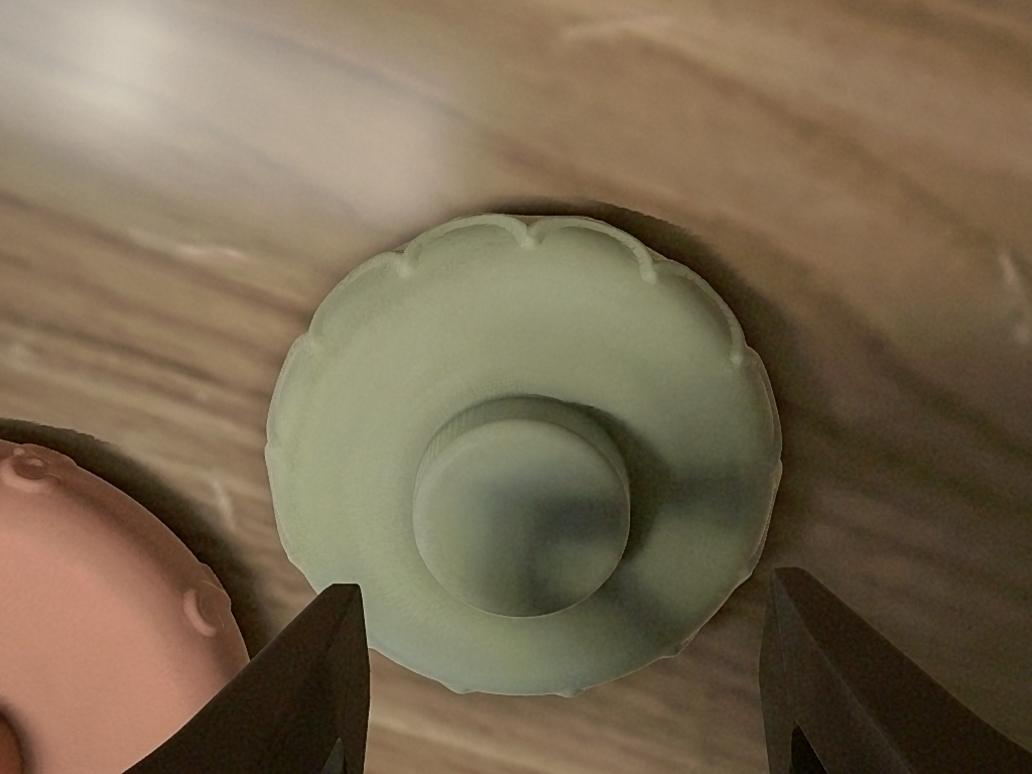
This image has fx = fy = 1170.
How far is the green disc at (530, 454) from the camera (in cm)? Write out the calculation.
Actual size ≈ 6.5 cm
Endpoints: (266, 446), (782, 463)
Size in the image = sqrt((782 - 266)^2 + (463 - 446)^2) = 516 px
Depth = focal length * actual size / size in the image = 1170 * 6.5 / 516 = 14.7 cm
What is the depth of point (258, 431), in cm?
16.3
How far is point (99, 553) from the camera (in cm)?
15.2
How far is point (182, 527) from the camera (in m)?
0.17
